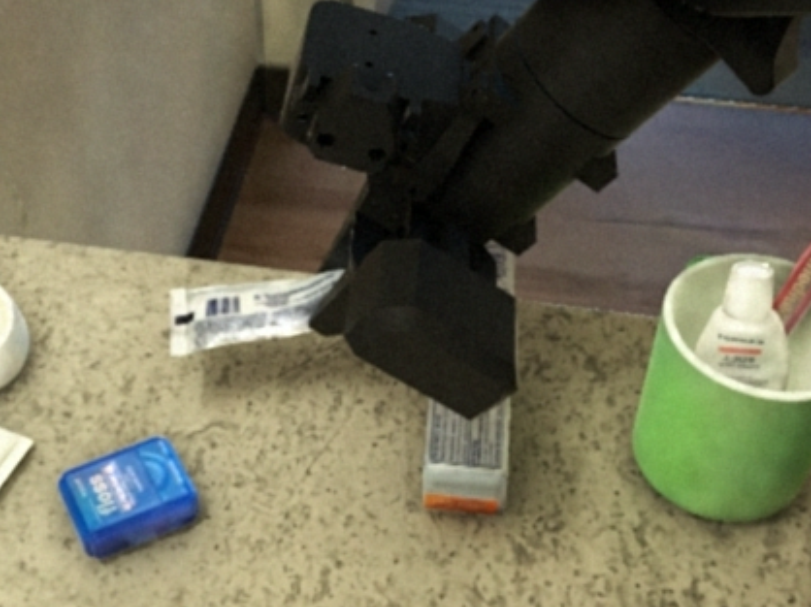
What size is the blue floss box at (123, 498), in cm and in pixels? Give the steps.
Actual size ~ 5.2 cm
Edge pixels: (70, 520), (187, 473)
Size in the image = sqrt((187 - 70)**2 + (520 - 473)**2) = 126 px
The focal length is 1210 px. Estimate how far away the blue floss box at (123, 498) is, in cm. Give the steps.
Distance from the camera = focal length * actual size / size in the image = 1210 * 5.2 / 126 = 49.9 cm
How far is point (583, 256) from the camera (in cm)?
183.8
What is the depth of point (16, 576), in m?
0.498
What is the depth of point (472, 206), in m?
0.438
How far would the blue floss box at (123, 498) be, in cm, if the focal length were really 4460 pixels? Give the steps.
Distance from the camera = focal length * actual size / size in the image = 4460 * 5.2 / 126 = 184.1 cm
